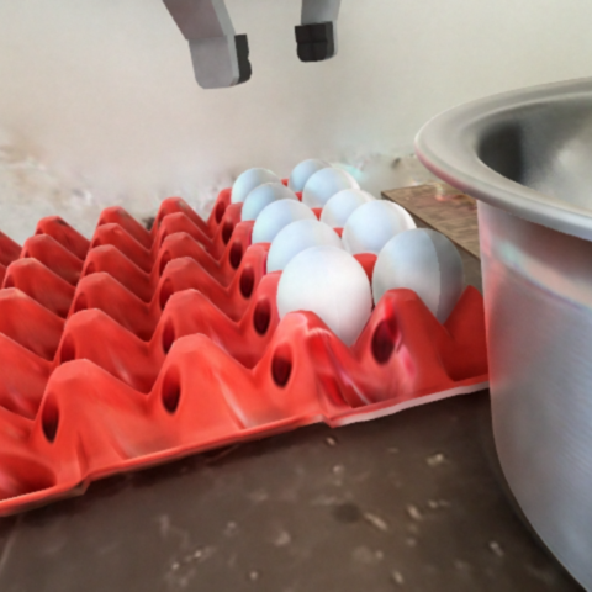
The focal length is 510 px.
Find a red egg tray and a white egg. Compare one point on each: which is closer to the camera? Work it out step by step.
Red egg tray: pixel (56, 320), depth ~ 28.4 cm
White egg: pixel (347, 284), depth ~ 22.3 cm
Compare the depths: 22.3 < 28.4
Closer to the camera: white egg
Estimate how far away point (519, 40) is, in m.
0.493
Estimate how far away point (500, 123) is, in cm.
19.0
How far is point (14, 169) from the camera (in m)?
0.446
